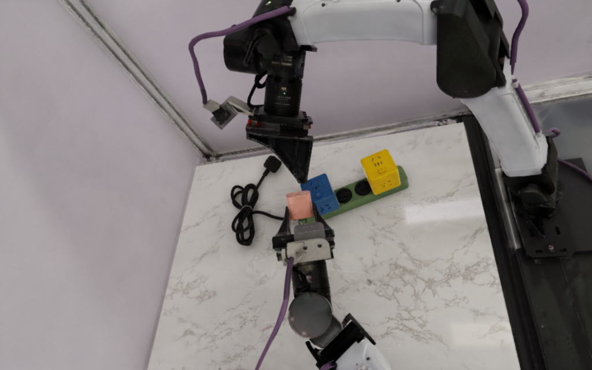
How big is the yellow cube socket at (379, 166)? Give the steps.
True size: about 8.2 cm
Opposite edges: (374, 153), (388, 190)
Apparent size = sqrt((388 - 374)^2 + (190 - 153)^2) = 40 px
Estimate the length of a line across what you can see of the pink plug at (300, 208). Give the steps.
True size: about 4.8 cm
Opposite edges: (297, 192), (302, 218)
Apparent size = sqrt((302 - 297)^2 + (218 - 192)^2) = 26 px
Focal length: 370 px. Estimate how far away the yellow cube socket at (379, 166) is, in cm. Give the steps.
Depth = focal length * true size / apparent size = 370 * 8.2 / 40 = 75.8 cm
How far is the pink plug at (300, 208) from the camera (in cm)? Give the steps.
Depth = focal length * true size / apparent size = 370 * 4.8 / 26 = 68.3 cm
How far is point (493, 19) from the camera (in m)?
0.439
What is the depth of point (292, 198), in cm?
64.4
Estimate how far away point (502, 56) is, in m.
0.466
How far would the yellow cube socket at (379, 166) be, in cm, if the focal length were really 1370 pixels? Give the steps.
Depth = focal length * true size / apparent size = 1370 * 8.2 / 40 = 280.8 cm
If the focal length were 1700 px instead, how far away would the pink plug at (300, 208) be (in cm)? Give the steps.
Depth = focal length * true size / apparent size = 1700 * 4.8 / 26 = 313.8 cm
